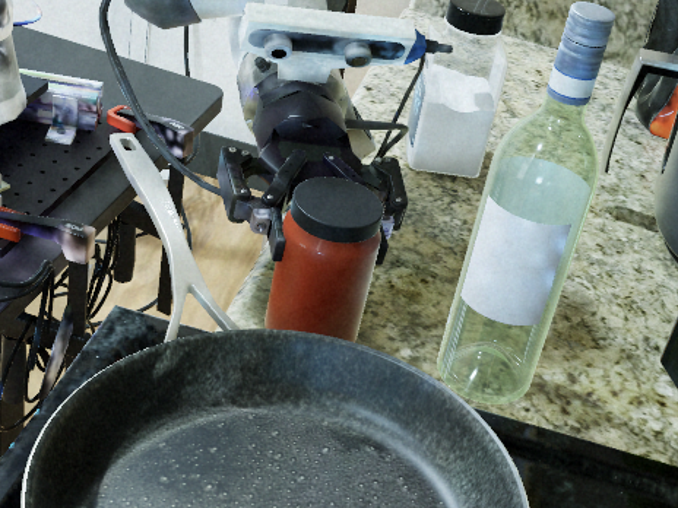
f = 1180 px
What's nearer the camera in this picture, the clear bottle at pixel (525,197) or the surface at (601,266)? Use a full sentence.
For the clear bottle at pixel (525,197) versus the surface at (601,266), closer to the camera is the clear bottle at pixel (525,197).
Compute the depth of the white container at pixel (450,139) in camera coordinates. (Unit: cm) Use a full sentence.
The distance between the lens and the white container at pixel (450,139) is 114.5 cm.
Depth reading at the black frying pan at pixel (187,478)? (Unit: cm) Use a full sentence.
The black frying pan at pixel (187,478) has a depth from the camera of 69.1 cm.
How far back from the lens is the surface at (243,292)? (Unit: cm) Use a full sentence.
The surface at (243,292) sits 96.2 cm from the camera.
